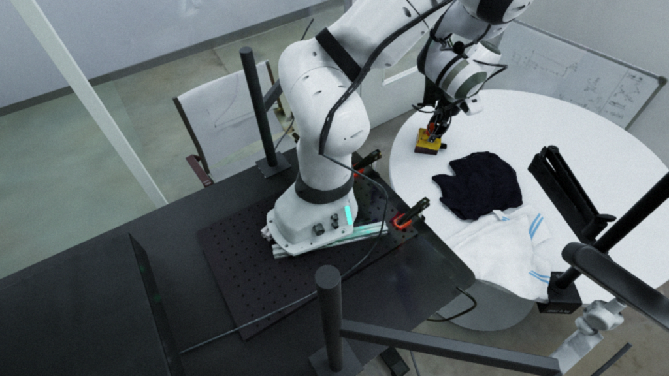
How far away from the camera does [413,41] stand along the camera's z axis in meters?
0.529

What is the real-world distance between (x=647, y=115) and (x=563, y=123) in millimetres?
926

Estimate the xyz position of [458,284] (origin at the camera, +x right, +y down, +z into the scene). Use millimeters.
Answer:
(271, 212, 763)

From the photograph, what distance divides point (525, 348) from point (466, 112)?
1078 mm

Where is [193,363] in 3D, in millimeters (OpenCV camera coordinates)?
(-275, 342, 677)

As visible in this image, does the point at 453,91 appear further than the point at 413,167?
No

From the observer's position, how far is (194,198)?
93.8 cm

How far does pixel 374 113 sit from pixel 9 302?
1.978 m

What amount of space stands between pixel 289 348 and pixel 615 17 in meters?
2.141

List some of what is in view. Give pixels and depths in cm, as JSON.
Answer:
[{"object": "black stand", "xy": [555, 181], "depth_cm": 83.6}, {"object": "black cloth", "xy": [482, 183], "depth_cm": 108.9}, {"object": "white towel", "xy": [514, 233], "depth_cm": 97.6}]

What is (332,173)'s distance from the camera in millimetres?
679

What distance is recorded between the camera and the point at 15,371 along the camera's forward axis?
23.44 inches

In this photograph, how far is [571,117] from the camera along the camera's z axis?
1.307 metres

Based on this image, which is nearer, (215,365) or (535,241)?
(215,365)

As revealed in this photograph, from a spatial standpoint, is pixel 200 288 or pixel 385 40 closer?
pixel 385 40

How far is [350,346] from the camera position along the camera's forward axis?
2.262 feet

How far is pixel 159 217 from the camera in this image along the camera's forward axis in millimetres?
903

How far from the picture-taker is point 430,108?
1372mm
